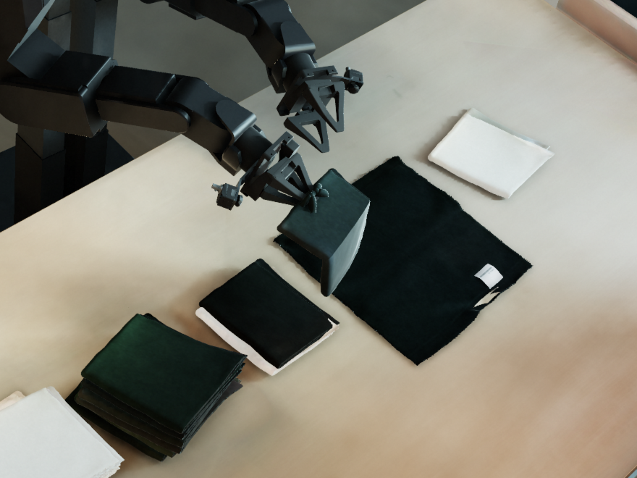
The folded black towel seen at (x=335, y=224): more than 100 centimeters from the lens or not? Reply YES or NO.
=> YES
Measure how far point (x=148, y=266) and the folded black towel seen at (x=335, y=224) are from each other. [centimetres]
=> 32
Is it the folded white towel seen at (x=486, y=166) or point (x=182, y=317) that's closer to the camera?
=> point (x=182, y=317)
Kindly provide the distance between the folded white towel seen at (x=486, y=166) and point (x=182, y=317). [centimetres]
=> 64
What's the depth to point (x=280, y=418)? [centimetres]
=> 189
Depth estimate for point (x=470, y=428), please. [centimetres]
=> 194
